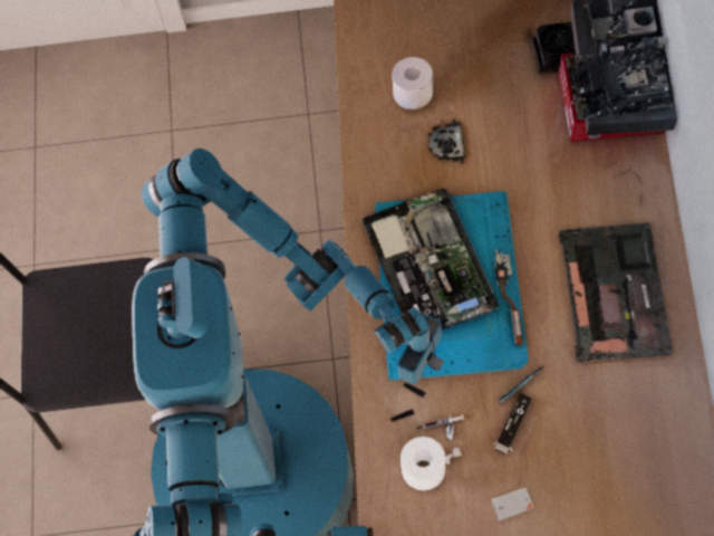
the black desktop motherboard seen at (614,86) z-depth:
3.15 meters
lens-to-blue work mat seen at (478,221) distance:
3.18 meters
greater camera distance (pixel (164,363), the white paper roll seen at (420,95)):
the white paper roll seen at (420,95)
